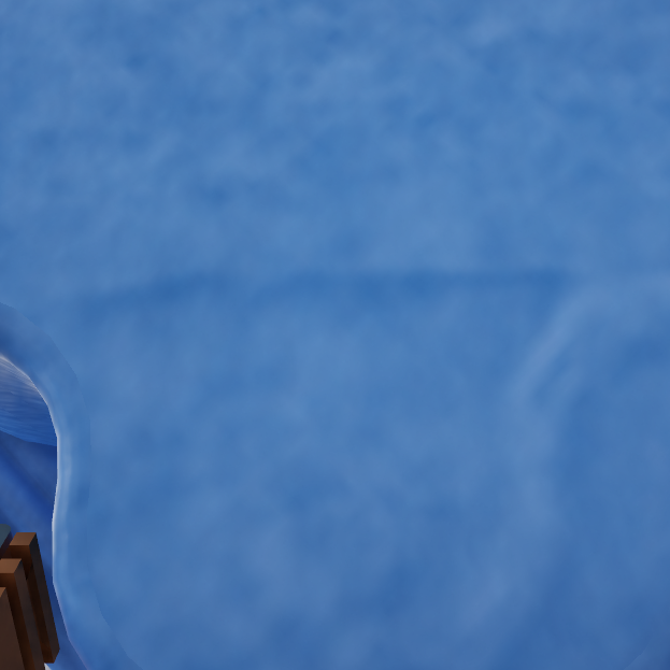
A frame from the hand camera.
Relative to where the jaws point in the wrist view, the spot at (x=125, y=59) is 5cm up.
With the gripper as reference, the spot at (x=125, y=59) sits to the left.
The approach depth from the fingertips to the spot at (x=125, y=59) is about 2cm.
